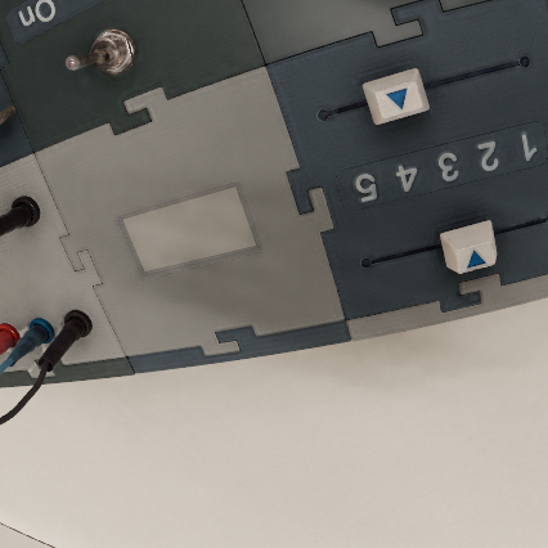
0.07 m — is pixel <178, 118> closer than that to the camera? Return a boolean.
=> false
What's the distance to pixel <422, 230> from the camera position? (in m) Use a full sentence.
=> The image puts pixel <422, 230> at a depth of 0.185 m.
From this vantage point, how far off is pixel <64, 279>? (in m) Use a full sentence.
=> Pixel <64, 279> sits 0.217 m from the camera.
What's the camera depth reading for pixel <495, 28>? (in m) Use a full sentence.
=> Measured from the camera, pixel <495, 28> is 0.150 m away.
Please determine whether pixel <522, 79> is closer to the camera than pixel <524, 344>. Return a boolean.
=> true
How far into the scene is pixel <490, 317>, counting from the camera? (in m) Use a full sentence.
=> Pixel <490, 317> has a depth from the camera of 0.292 m.
